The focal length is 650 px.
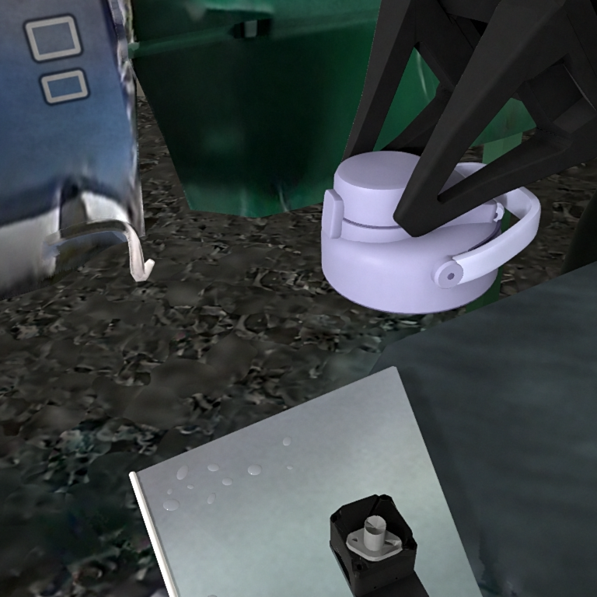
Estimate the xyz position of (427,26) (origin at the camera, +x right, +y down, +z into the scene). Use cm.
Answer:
(4.8, -10.1, 24.1)

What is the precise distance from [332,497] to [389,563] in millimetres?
199

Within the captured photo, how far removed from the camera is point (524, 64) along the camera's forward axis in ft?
0.640

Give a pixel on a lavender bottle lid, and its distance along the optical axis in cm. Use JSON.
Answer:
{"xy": [366, 183], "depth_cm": 22.7}

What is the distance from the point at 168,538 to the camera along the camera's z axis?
0.412m

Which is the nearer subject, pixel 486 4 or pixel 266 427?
pixel 486 4

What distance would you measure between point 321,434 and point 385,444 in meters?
0.047

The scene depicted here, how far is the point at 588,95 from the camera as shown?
0.209 m

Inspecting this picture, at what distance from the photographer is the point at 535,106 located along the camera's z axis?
219 millimetres

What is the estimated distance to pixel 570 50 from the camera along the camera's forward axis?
0.195 meters

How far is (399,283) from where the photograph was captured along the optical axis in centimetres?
23.0

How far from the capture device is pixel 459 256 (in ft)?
0.734

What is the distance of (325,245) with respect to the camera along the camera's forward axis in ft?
0.817

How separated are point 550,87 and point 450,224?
5.6cm

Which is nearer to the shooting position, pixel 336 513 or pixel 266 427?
pixel 336 513

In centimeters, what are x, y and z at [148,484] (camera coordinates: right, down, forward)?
(-10.4, 12.8, 44.8)

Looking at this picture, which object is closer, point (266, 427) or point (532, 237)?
point (532, 237)

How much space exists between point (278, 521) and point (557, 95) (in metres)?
0.308
